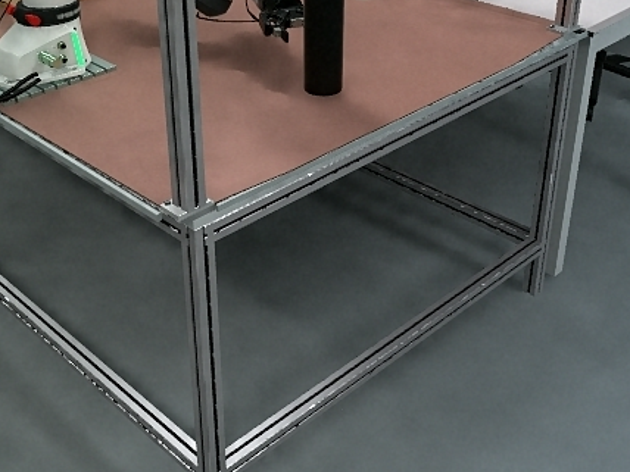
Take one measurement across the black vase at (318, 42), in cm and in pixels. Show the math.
Real size ~ 7.6 cm
Edge pixels: (303, 42), (342, 42)
Apparent size = 342 - 303 = 39 px
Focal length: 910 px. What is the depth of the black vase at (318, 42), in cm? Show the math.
Distance = focal length * real size / apparent size = 910 * 7.6 / 39 = 177.3 cm
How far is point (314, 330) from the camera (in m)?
2.348
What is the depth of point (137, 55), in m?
2.035
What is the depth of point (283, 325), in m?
2.366
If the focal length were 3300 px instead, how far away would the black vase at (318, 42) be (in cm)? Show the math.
Distance = focal length * real size / apparent size = 3300 * 7.6 / 39 = 643.1 cm
